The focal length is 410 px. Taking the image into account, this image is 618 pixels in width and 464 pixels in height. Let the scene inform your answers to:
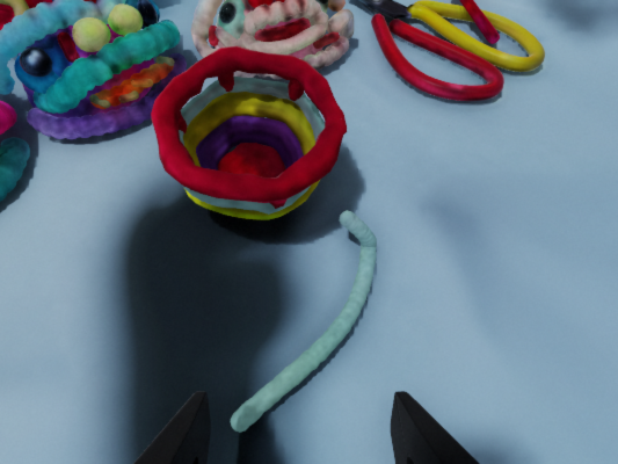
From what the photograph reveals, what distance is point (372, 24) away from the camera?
0.269m

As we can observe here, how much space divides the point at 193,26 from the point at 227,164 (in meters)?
0.103

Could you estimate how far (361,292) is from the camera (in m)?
0.159

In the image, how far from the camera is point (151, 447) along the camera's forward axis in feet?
0.261

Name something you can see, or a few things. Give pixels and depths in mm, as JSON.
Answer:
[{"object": "pale pipe cleaner", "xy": [343, 325], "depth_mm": 150}, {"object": "loose red pipe cleaner", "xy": [489, 31], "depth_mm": 261}]

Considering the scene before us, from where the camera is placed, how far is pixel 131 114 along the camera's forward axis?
0.208 m

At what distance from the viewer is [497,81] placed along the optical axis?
232 mm

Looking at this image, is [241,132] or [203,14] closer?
[241,132]

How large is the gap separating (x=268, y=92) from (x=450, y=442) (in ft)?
0.494

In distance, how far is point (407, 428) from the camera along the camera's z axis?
9.7cm

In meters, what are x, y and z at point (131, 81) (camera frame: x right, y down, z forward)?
(-0.090, -0.076, 0.204)

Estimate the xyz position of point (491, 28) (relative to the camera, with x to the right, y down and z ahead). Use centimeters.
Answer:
(11.2, -12.6, 26.1)

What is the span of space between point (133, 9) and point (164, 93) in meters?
0.075

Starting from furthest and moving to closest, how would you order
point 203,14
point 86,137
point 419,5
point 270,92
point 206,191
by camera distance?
point 419,5 > point 203,14 > point 86,137 > point 270,92 > point 206,191

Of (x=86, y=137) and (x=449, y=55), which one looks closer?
(x=86, y=137)

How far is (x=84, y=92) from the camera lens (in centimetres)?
19.4

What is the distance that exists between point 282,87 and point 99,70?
0.089m

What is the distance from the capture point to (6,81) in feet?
0.668
